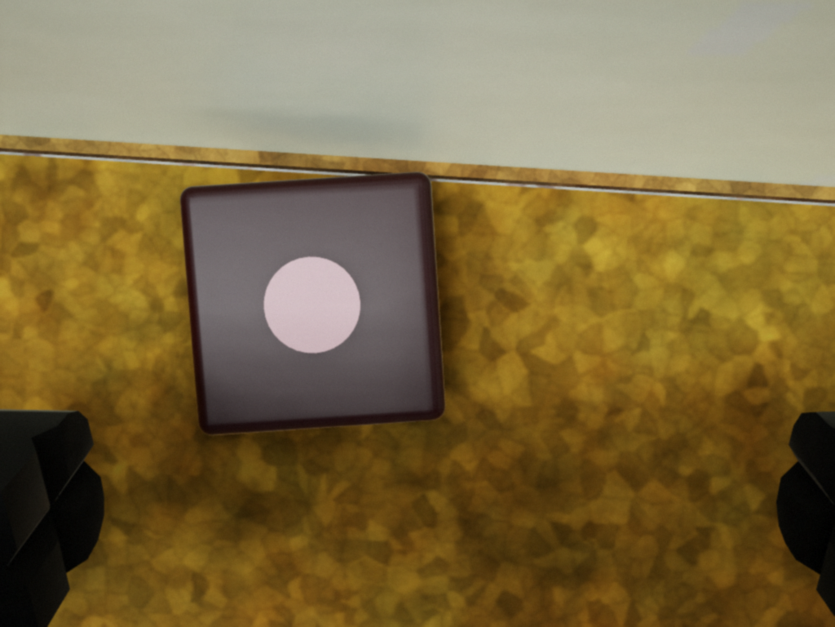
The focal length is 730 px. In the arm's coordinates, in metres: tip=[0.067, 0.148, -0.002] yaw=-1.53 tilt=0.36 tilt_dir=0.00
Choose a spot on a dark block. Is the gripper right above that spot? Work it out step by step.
Dark block: at (273, 350)
Going straight down, the gripper lands at: (427, 387)
Error right in the picture ≈ -0.024 m
Error up in the picture ≈ 0.011 m
Picture right, in the arm's axes = (cos(yaw), sin(yaw)) = (cos(-1.53), sin(-1.53)) = (0.041, -0.999)
Picture up, in the arm's axes = (-sin(yaw), cos(yaw)) = (0.999, 0.041)
Move = error right · picture right + error up · picture up = -0.024 · (0.041, -0.999) + 0.011 · (0.999, 0.041) = (0.010, 0.024) m
Target = tip + move = (0.067, 0.148) + (0.010, 0.024) = (0.077, 0.172) m
Distance to move = √(0.010² + 0.024²) = 0.026 m
Lined up (within 0.02 m)? 0.026 ≥ 0.02, so no
